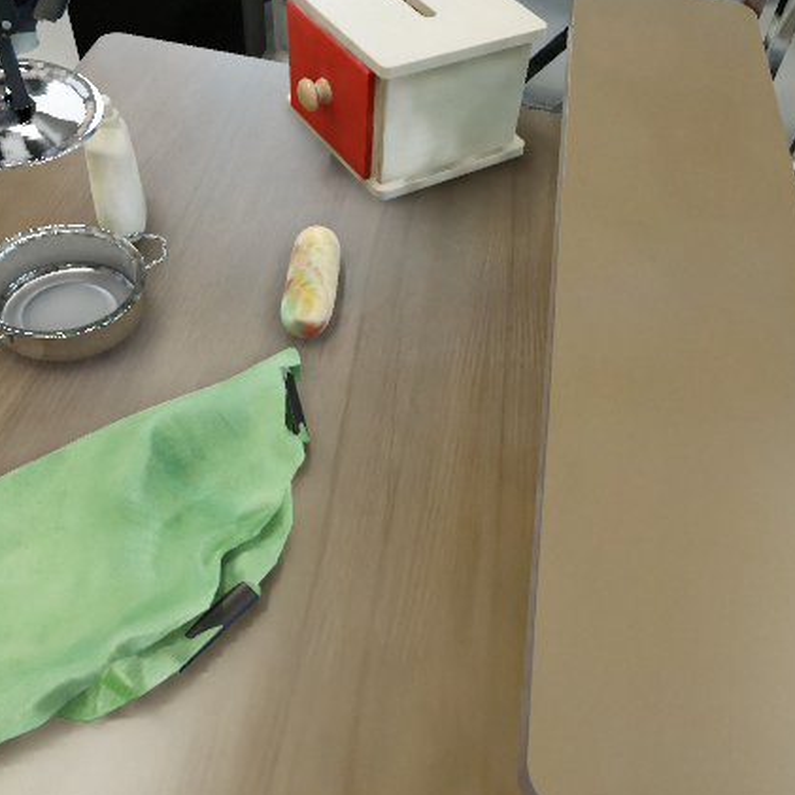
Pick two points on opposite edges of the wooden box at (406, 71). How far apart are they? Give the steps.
Physical span: about 18.6 cm
Endpoints: (290, 93), (530, 49)
Apparent span = sqrt((530 - 290)^2 + (93 - 49)^2) = 244 px
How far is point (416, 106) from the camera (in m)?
0.606
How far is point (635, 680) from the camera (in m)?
0.294
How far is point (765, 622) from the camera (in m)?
0.317
